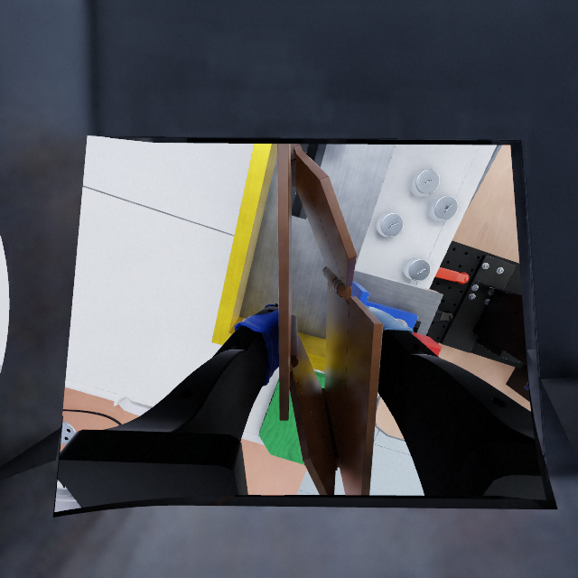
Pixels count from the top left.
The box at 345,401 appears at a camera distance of 11.8 cm.
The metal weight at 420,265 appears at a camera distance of 27.7 cm.
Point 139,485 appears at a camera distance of 4.3 cm.
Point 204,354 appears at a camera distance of 32.4 cm.
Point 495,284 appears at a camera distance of 47.2 cm.
